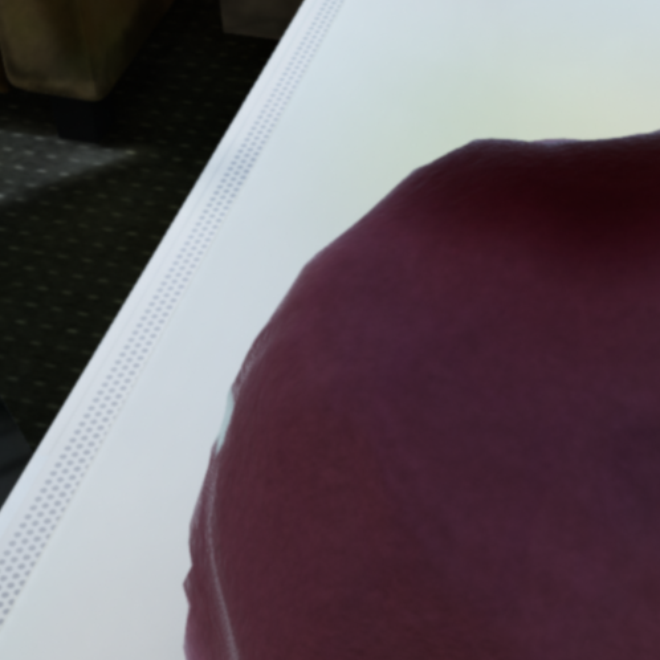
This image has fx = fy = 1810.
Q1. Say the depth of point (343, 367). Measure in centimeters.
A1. 33.1 cm

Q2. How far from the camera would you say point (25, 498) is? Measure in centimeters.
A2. 76.7 cm

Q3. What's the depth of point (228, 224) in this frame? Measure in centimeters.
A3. 63.1 cm

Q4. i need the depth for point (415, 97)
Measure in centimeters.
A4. 68.0 cm

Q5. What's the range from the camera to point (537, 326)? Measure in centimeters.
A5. 32.3 cm

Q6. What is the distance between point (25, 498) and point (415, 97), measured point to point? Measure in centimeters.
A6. 24.2 cm

